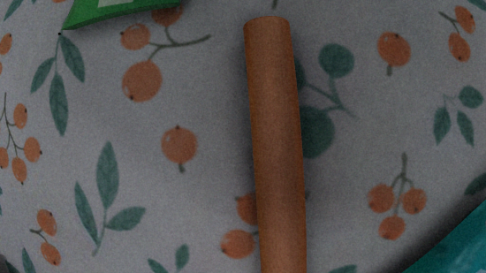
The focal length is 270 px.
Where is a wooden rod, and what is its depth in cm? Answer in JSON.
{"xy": [276, 250], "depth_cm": 13.7}
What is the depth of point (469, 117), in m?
0.143
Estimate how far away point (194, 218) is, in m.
0.165
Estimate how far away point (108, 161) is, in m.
0.168
